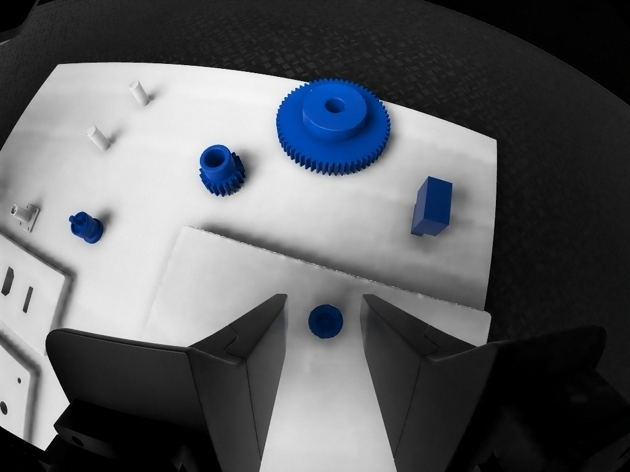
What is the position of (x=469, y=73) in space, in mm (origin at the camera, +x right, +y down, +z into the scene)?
(118, -125, 198)

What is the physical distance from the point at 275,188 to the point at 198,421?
0.130 m

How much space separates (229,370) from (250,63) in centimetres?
20.9

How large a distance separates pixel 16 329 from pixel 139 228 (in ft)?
0.359

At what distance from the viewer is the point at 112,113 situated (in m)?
0.176

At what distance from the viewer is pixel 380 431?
0.363ft

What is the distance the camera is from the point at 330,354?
0.121 metres

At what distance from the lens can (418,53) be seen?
0.203m

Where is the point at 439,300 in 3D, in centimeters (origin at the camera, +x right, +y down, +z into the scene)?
(5.5, 2.8, 12.8)

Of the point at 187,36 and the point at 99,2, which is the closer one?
the point at 187,36

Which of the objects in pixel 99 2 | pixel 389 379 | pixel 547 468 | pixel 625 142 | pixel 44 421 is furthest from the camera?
pixel 99 2

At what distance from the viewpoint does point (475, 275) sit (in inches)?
5.71

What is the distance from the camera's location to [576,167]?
17.6 centimetres

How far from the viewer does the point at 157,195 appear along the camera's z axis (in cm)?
15.6

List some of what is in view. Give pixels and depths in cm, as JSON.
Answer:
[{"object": "small blue fastener", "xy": [328, 324], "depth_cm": 11.5}]

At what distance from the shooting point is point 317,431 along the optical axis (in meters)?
0.111

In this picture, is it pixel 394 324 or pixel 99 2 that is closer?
pixel 394 324

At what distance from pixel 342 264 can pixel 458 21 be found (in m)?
0.251
